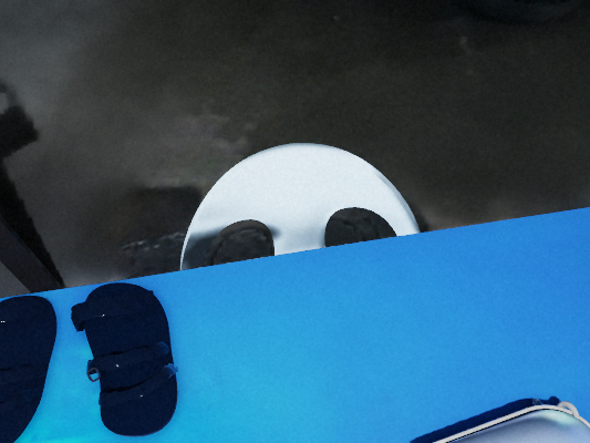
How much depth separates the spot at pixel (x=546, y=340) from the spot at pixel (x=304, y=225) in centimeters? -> 23.9 cm
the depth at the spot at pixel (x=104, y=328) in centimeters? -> 78.5 cm
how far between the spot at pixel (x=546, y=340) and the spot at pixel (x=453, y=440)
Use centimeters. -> 18.7 cm
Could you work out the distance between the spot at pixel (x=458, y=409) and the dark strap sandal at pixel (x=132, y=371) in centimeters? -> 36.8 cm
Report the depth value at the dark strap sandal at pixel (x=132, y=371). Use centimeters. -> 75.8 cm
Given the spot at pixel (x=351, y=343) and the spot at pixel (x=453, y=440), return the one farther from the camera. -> the spot at pixel (x=351, y=343)
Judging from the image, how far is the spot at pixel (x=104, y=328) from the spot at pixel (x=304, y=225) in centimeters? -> 34.9 cm
